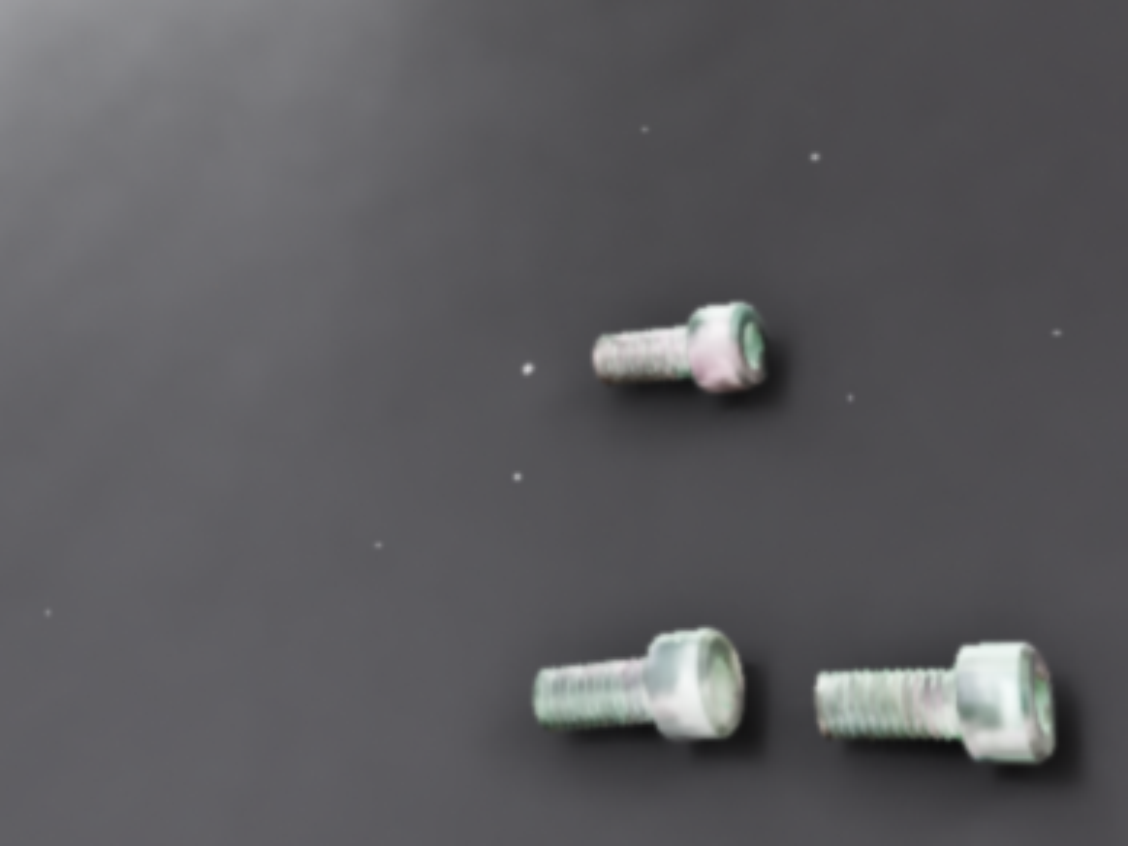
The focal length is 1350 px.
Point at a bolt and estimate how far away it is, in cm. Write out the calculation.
Position in the image: (1021, 719)
Edges: (816, 702), (1052, 702)
Span in the image = 1052 - 816 = 236 px
Actual span ≈ 2.5 cm
Depth = focal length · actual span / span in the image = 1350 · 2.5 / 236 = 14.3 cm
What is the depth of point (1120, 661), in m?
0.152
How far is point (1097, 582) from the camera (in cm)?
15.9
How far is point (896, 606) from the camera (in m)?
0.166
